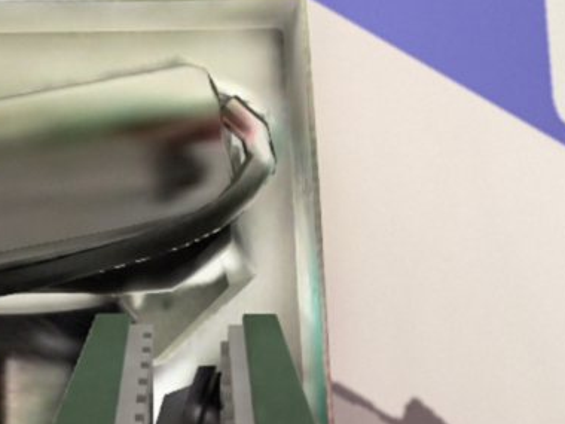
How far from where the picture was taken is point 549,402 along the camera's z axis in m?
0.199

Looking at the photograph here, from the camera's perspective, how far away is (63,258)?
14.0 centimetres

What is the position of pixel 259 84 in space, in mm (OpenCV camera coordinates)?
(-3, -19, 151)

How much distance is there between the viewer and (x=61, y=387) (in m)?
0.139

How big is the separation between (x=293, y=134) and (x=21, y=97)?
0.132ft

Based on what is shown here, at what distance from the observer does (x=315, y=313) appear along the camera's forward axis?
0.136 metres

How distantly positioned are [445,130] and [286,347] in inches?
3.45

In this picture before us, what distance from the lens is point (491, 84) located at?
205 mm

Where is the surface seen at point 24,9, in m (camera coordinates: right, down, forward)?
(-0.036, -0.028, 0.135)

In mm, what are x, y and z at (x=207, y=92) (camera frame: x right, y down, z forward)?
(-11, -17, 144)

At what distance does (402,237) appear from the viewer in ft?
0.650

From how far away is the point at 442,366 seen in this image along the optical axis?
0.643 ft

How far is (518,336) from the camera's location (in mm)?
199

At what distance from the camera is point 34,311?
0.141 metres

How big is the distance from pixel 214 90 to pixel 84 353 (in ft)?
0.144
